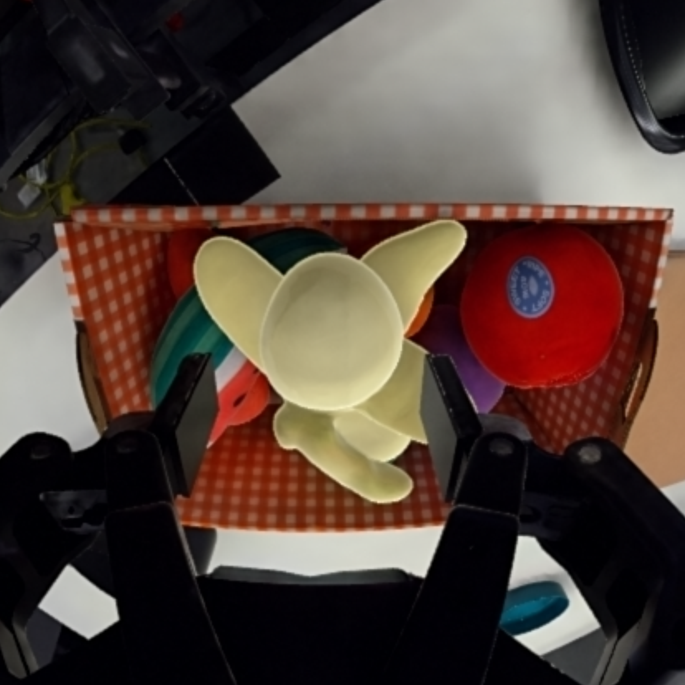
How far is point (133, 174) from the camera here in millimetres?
949

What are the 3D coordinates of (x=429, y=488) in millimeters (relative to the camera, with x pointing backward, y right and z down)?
(-261, 50, 88)

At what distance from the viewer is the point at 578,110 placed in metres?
0.227

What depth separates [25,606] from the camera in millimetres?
68

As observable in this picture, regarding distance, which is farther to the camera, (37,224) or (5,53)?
(37,224)

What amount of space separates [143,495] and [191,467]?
0.032 meters

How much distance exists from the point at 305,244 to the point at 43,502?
14.8 cm

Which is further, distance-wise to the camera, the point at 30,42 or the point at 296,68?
the point at 296,68

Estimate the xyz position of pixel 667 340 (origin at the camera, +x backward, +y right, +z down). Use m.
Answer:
(-0.297, 0.249, 0.014)

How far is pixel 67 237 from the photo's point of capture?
0.531ft

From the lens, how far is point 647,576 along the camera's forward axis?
0.062 meters

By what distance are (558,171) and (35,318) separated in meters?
0.372

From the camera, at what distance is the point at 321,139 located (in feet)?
0.768

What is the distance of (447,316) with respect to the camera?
9.39 inches

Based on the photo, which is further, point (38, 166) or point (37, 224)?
point (37, 224)

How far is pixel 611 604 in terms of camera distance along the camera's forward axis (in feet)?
0.235

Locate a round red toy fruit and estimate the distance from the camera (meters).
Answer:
[560,321], 0.177 meters

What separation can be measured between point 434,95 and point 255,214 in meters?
0.139
